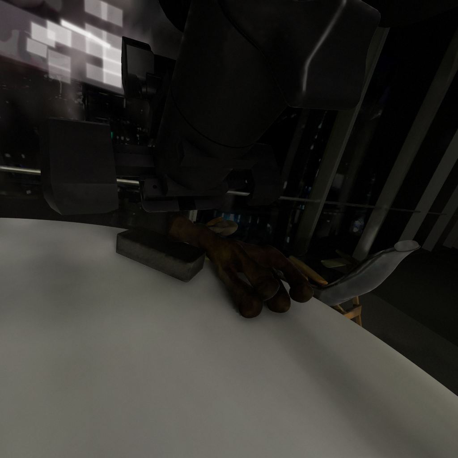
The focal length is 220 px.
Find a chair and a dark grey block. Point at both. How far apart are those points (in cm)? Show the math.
Chair: pixel (348, 286), depth: about 144.1 cm
Dark grey block: pixel (132, 244), depth: about 30.6 cm
Gap across the image: about 99.7 cm
Depth gap = 144.1 - 30.6 = 113.5 cm
Distance = sqrt(gap across the image^2 + depth gap^2) = sqrt(99.7^2 + 113.5^2) = 151.1 cm
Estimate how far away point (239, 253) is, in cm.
28.9
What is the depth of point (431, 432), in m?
0.18
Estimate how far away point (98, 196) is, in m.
0.14
